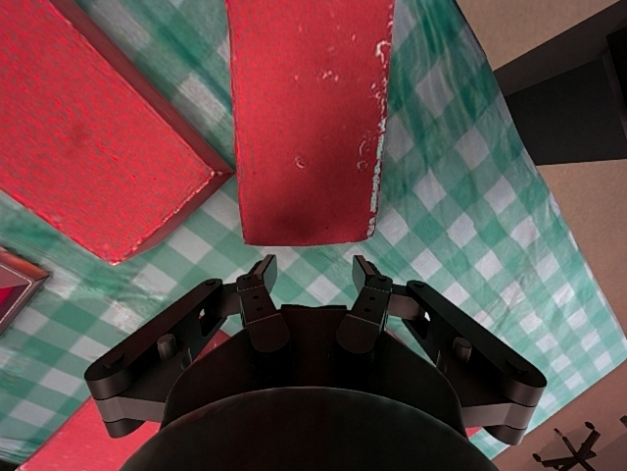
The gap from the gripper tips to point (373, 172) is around 9.2 centimetres.
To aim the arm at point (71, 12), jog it 15.4 centimetres left and 17.0 centimetres up.
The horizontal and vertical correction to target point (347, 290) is 4.1 centimetres right and 6.4 centimetres down.
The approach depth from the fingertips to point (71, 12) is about 0.6 centimetres.
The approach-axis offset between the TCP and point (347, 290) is 6.5 centimetres.
